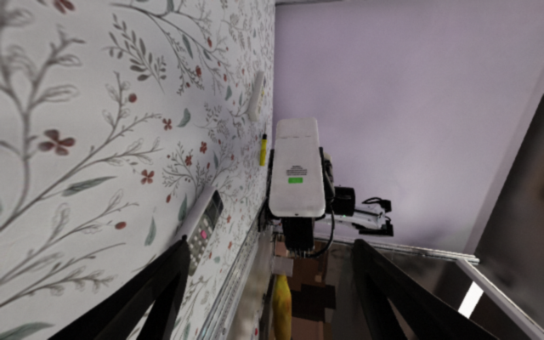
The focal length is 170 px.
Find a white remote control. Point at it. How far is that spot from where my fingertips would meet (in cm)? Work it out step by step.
Where the fingertips would meet: pixel (271, 250), depth ≈ 9.3 cm
White remote control: pixel (304, 200), depth ≈ 16.8 cm
Ahead = object depth - fingertip depth = 16.8 - 9.3 = 7.5 cm
Right of the fingertips ≈ 3.2 cm
Down from the fingertips ≈ -1.4 cm
Total distance = sqrt(ahead^2 + right^2 + down^2) = sqrt(7.5^2 + 3.2^2 + (-1.4)^2) = 8.3 cm
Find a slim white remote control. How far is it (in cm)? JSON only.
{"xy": [257, 93], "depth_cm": 42.9}
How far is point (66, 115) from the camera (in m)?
0.099
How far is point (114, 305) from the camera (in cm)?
5.3
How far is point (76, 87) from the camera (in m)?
0.102
